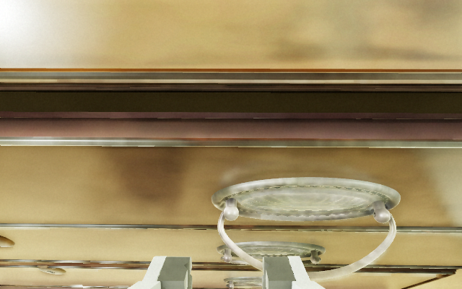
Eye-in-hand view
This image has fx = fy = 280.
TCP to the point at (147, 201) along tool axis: 5 centimeters
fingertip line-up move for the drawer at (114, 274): left: 15 centimeters, then down: 17 centimeters
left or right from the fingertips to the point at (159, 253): left
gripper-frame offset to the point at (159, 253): left: 7 centimeters, then down: 9 centimeters, then forward: 16 centimeters
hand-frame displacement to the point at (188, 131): left: 2 centimeters, then up: 6 centimeters, then forward: 1 centimeter
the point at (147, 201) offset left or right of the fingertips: left: 5 centimeters
